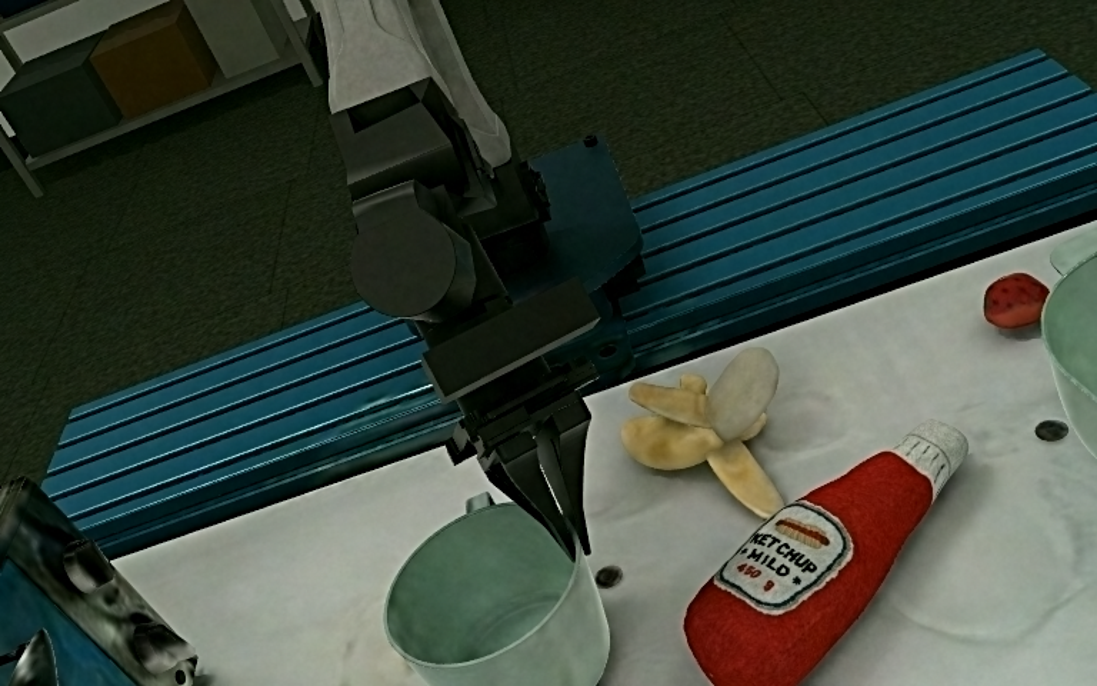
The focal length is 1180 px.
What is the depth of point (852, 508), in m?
0.684
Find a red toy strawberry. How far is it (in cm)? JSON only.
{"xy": [1013, 297], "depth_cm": 82.7}
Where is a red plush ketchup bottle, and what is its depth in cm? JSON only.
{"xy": [780, 563], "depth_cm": 65.6}
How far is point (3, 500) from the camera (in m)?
0.734
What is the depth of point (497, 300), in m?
0.677
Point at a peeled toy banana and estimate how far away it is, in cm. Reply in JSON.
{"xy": [677, 429], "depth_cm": 82.2}
